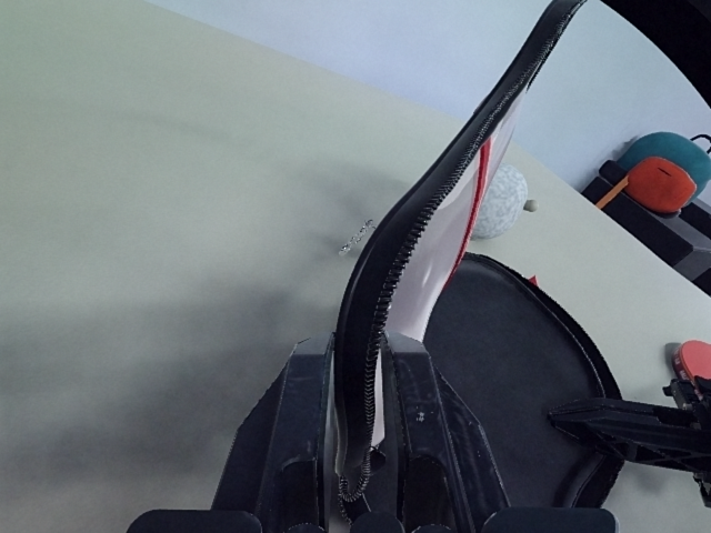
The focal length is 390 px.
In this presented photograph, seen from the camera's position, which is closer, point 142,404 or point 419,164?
point 142,404

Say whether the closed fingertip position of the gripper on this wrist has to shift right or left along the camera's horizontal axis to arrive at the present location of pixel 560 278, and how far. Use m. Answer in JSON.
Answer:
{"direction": "right", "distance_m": 0.231}

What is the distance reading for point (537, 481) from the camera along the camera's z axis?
20.6 centimetres

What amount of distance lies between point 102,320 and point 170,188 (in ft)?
0.371

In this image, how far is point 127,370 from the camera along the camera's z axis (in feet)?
0.513

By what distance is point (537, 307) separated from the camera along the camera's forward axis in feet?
1.155

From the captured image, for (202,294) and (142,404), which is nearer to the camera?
(142,404)

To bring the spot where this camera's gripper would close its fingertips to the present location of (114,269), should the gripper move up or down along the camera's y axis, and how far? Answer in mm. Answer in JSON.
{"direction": "up", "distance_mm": 19}

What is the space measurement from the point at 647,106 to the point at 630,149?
5.84 inches

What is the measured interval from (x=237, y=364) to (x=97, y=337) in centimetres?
5.7

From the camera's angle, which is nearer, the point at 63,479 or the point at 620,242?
the point at 63,479

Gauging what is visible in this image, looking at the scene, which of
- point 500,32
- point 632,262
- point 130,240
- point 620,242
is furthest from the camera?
point 500,32

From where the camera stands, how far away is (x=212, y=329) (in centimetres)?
18.8

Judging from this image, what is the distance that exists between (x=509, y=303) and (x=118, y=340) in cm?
29.1

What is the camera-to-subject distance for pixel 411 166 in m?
0.501

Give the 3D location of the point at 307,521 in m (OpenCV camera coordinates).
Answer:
(-0.008, 0.040, 0.061)

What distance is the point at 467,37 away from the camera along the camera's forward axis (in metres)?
0.800

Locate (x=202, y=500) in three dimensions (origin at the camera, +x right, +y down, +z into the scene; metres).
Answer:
(-0.053, 0.081, 0.136)

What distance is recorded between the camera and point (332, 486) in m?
0.159

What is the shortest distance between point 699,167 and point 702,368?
4.045 ft

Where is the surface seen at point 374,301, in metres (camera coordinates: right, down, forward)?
(0.004, 0.007, 0.081)

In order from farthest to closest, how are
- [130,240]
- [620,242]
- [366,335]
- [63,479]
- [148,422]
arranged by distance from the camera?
[620,242] > [130,240] > [148,422] > [63,479] > [366,335]

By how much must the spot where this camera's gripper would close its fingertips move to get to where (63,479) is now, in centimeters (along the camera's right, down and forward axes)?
(-9.3, 4.7, 1.3)

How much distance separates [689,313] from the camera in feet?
1.870

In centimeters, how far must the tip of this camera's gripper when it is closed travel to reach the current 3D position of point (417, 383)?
4.1

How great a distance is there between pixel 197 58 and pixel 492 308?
0.415 metres

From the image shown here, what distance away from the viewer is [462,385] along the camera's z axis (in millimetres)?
236
